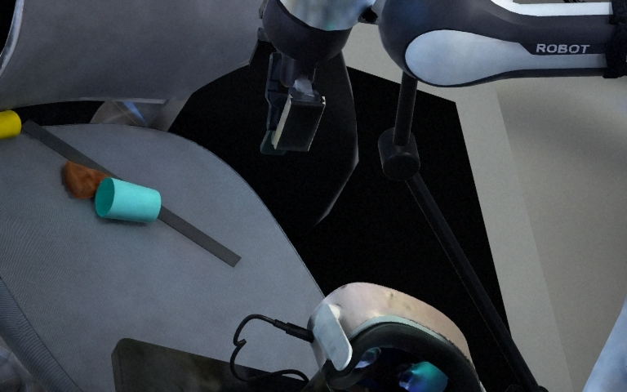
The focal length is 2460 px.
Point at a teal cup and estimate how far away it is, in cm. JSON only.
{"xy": [127, 206], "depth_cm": 291.0}
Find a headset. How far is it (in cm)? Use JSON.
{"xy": [397, 339], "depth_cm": 234.4}
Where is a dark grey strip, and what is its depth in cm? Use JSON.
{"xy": [233, 258], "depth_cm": 297.8}
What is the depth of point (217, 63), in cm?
304.7
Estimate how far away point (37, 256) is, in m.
2.82
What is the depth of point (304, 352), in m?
2.92
